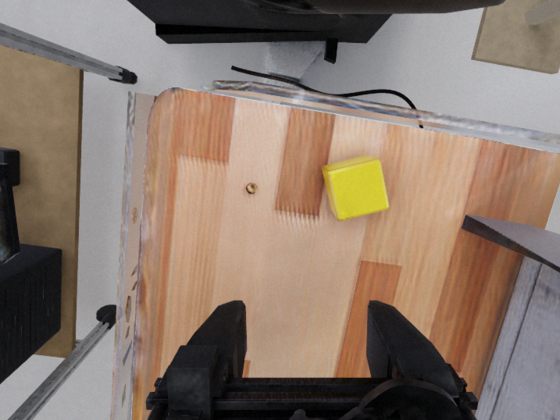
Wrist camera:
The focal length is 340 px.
1. Please tell me the depth of the yellow cube near <362, 193> as seen from the camera. Use a full sentence.
The distance from the camera to the yellow cube near <362, 193> is 18.3 cm.
2. Can you estimate how far the surface at <388, 137> is from the yellow cube near <362, 193>? Use a full sentence.
Between the yellow cube near <362, 193> and the surface at <388, 137>, the distance is 4.7 cm.
3. Tell me how far it is between the surface at <46, 209> and the surface at <151, 15>. Use a full sentence.
The direct distance between the surface at <46, 209> and the surface at <151, 15> works out to 37.2 cm.
4. Tell me which of the surface at <468, 210> and the surface at <514, 46> is more distant from the lens. Use a full sentence.
Looking at the surface at <468, 210> and the surface at <514, 46>, the one further back is the surface at <514, 46>.
5. For this photo, is the surface at <388, 137> or the surface at <151, 15> closer to the camera? Use a full sentence.
Of the surface at <388, 137> and the surface at <151, 15>, the lower depth value goes to the surface at <388, 137>.
6. Compute the depth of the surface at <319, 179> in camera coordinates. Tell me briefly.
The depth of the surface at <319, 179> is 21.1 cm.
7. From the camera, how far is the surface at <472, 159>? Use a full sentence.
The range from the camera to the surface at <472, 159> is 20.8 cm.
